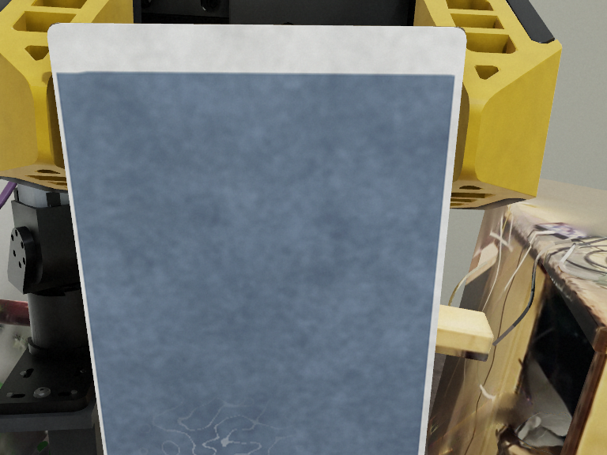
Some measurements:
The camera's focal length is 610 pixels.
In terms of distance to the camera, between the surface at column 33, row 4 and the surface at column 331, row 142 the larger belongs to the surface at column 33, row 4.
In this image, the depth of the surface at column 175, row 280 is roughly 0.117 meters.
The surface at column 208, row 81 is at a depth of 0.104 meters.
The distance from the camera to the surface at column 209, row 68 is 0.103 meters.
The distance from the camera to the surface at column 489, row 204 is 0.156 meters.
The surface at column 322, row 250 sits 0.115 meters from the camera.
